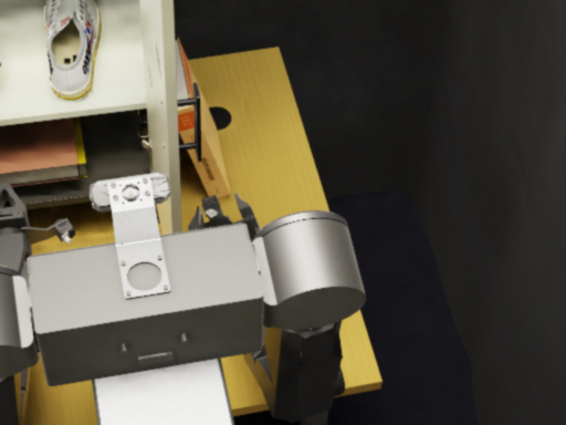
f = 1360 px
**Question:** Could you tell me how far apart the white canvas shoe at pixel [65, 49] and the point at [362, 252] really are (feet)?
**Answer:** 4.2 ft

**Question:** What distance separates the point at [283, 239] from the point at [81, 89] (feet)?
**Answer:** 2.2 ft

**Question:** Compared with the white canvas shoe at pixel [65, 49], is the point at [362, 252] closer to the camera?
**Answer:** Nope

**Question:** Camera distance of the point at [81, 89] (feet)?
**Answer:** 7.1 ft

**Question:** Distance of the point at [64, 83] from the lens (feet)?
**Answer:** 7.0 ft

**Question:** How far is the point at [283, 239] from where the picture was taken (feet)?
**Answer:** 5.3 ft

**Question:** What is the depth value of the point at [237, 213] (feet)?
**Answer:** 8.0 ft

